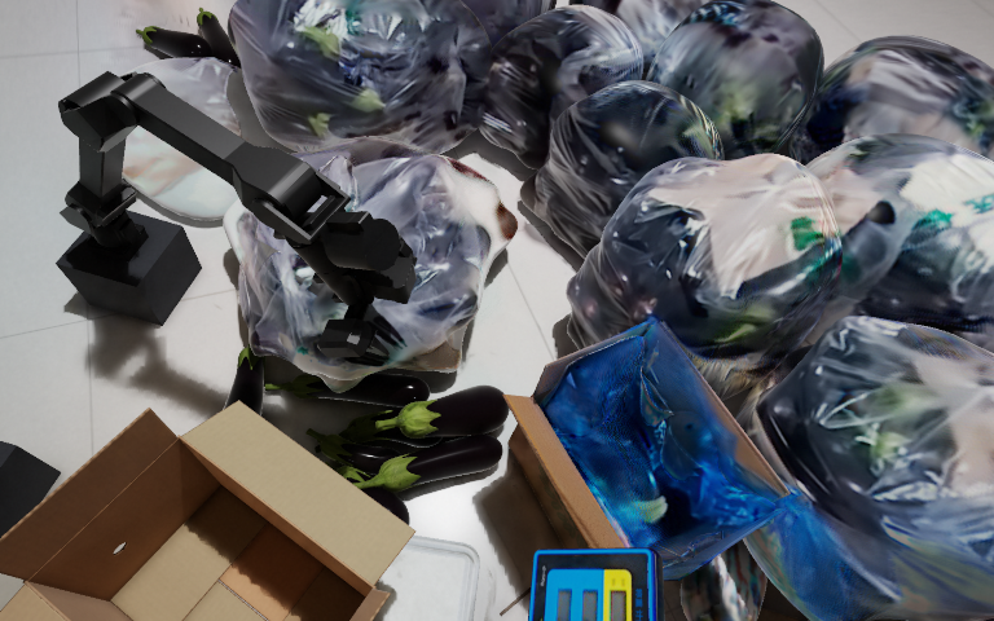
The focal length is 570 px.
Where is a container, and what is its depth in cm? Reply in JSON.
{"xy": [664, 446], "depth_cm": 85.9}
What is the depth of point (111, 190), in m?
0.827
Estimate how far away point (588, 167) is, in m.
1.078
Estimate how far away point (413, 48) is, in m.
1.105
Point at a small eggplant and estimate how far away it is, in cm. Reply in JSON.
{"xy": [339, 445], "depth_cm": 92.3}
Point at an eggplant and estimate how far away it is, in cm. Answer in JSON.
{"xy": [440, 418], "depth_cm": 90.4}
